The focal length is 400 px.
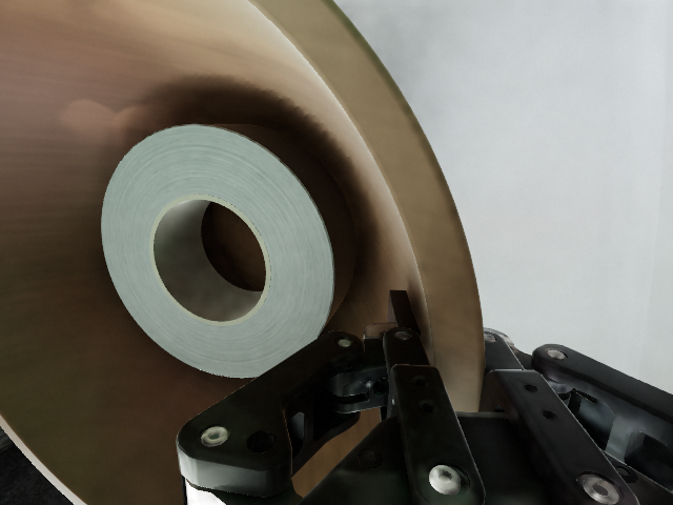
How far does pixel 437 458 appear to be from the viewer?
7.2cm

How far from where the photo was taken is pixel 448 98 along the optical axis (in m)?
0.246

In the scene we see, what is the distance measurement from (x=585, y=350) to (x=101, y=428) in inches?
12.65

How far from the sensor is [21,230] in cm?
25.3

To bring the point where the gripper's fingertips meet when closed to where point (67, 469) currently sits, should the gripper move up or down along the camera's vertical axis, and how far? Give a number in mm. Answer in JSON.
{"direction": "down", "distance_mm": 108}

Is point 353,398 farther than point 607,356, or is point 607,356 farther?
point 607,356

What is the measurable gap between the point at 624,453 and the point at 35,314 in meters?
0.318

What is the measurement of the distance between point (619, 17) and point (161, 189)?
0.844ft

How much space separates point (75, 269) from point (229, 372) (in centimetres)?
13.3

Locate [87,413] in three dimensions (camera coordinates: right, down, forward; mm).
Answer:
(-165, 107, 265)

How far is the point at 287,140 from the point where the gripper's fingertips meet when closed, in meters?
0.132

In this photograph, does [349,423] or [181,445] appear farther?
[349,423]

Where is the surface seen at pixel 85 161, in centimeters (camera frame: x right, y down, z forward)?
(-16.1, -5.8, 25.6)

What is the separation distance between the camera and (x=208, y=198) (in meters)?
0.222

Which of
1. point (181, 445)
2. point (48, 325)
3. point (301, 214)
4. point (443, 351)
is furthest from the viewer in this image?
point (48, 325)

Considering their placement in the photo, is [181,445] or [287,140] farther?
[287,140]

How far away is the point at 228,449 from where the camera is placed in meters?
0.078

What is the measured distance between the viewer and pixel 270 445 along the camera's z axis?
3.27 inches

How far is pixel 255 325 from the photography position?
23.9 centimetres

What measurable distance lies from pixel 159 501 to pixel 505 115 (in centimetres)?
31.0

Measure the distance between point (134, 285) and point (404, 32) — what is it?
0.231 m

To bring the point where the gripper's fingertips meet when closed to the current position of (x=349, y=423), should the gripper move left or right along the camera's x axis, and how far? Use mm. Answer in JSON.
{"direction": "left", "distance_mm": 31}

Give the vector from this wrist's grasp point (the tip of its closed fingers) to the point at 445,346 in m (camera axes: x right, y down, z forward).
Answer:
(-0.005, 0.001, -0.060)

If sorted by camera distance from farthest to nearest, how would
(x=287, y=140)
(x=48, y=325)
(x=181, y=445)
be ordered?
(x=48, y=325) → (x=287, y=140) → (x=181, y=445)

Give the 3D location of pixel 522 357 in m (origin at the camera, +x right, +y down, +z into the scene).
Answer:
(0.057, 0.032, 0.123)

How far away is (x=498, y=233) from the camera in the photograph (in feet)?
0.857

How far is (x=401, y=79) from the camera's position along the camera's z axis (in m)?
0.253
